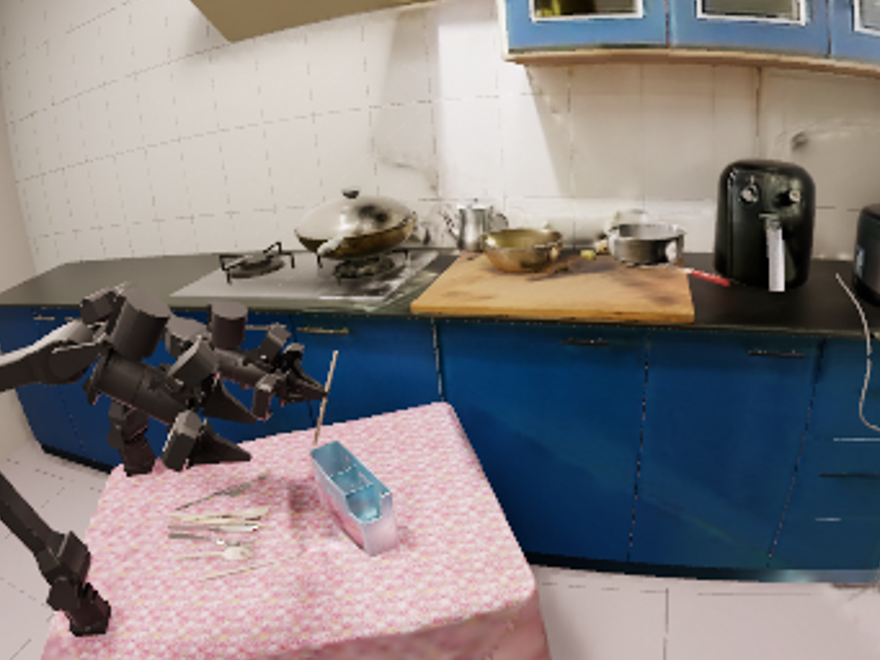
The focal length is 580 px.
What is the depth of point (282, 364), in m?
0.957
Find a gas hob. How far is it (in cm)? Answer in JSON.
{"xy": [236, 277], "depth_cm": 165.6}
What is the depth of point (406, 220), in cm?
151.0
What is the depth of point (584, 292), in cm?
128.0
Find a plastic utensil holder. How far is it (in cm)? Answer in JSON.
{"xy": [367, 534], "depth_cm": 86.1}
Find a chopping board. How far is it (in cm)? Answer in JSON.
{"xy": [659, 295], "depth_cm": 123.3}
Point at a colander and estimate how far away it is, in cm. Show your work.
Position in the image: (509, 259)
Endpoints: (483, 250), (561, 250)
Size in pixels = 561 - 483 = 78 px
Actual size ≈ 19.3 cm
Depth = focal length * actual size / size in pixels = 580 * 19.3 / 78 = 143.5 cm
